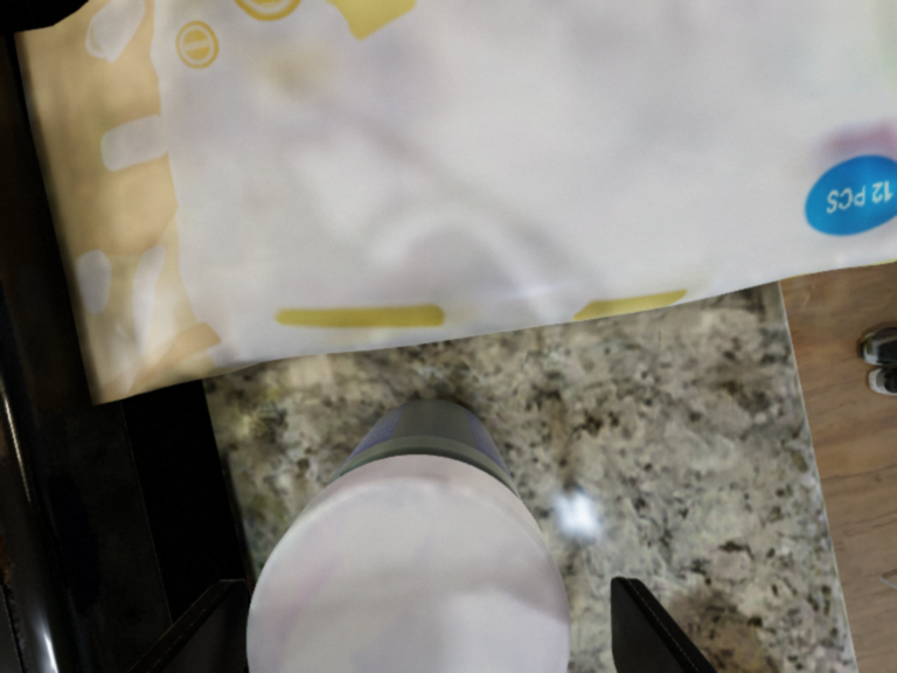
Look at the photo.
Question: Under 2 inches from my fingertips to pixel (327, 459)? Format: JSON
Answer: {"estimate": false}

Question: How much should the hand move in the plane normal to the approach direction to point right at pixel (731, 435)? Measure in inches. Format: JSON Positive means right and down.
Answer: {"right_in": 6, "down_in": -1}

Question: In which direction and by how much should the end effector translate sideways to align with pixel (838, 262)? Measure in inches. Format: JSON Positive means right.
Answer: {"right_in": 5}

